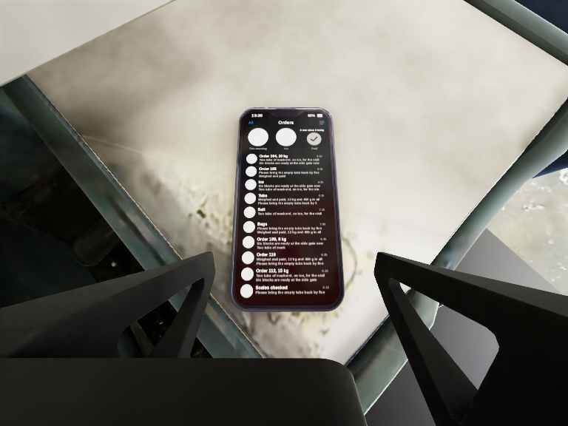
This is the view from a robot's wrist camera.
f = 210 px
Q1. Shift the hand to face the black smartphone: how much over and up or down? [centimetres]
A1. right: 0.4 / up: 0.6

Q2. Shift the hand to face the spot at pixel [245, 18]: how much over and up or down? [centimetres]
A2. left: 4.3 / up: 17.1

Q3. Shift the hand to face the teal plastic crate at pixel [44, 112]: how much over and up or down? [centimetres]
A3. left: 19.5 / up: 8.1

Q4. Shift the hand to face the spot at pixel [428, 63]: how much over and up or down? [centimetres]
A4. right: 12.5 / up: 12.5

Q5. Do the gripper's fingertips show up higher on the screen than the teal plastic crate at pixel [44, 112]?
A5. no

